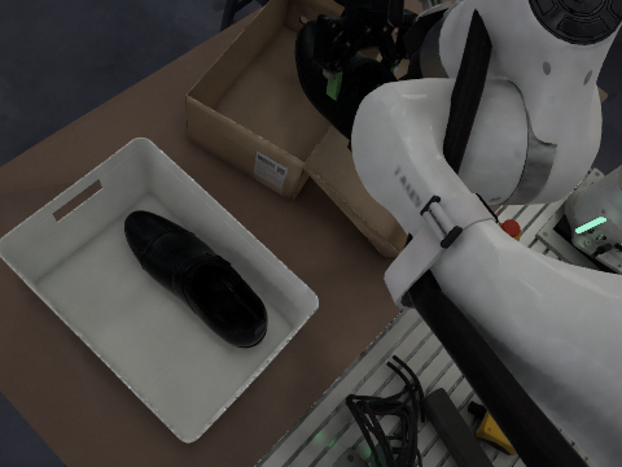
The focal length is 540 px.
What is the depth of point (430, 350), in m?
0.970
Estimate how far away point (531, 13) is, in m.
0.342
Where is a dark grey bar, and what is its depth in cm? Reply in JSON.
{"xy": [442, 405], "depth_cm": 88.9}
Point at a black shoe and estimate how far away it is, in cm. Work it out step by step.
Location: (219, 293)
Opposite edges: (128, 215), (265, 335)
Size in pixels = √((265 − 128)² + (335 − 215)²) = 182 px
True size ≈ 26.8 cm
Distance = focal length × true size ÷ size in pixels = 540 × 26.8 ÷ 182 = 79.5 cm
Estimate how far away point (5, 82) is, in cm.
186.8
